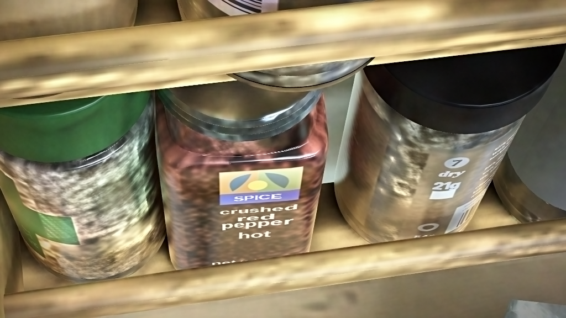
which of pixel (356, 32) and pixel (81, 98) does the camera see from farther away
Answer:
pixel (81, 98)
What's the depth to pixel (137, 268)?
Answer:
356 millimetres
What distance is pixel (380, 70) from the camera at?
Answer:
276 millimetres
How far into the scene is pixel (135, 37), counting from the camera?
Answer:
195 millimetres
